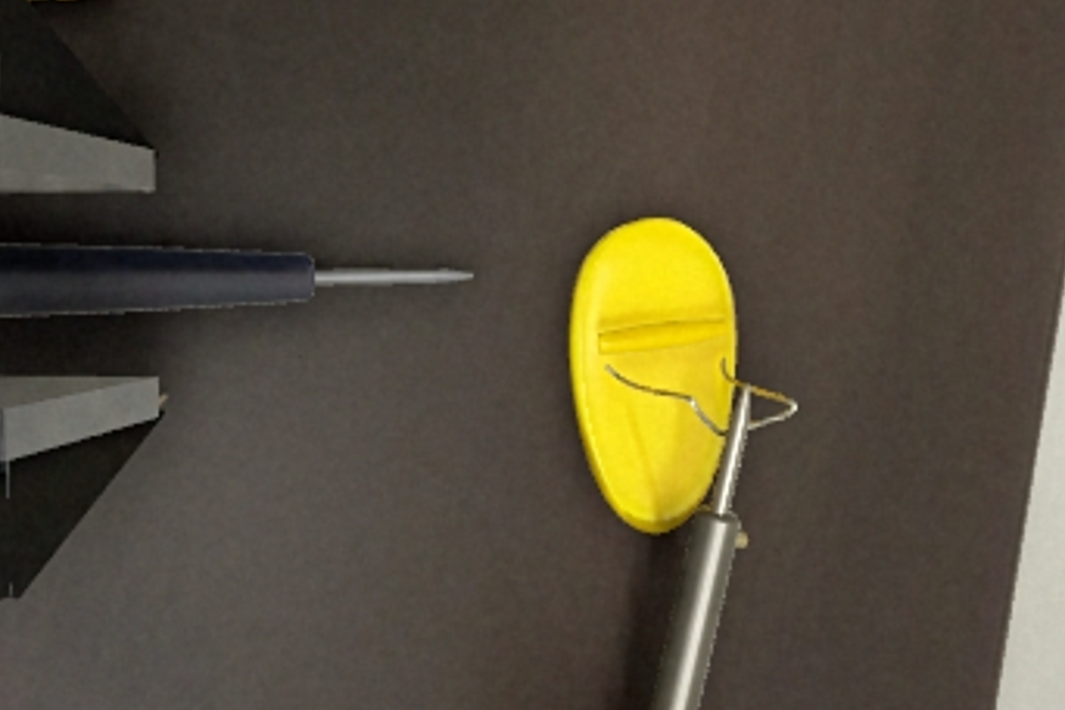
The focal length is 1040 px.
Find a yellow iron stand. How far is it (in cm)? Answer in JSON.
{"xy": [639, 400], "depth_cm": 22.4}
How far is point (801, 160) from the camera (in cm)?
24.7
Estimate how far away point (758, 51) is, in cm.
24.1
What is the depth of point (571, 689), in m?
0.224
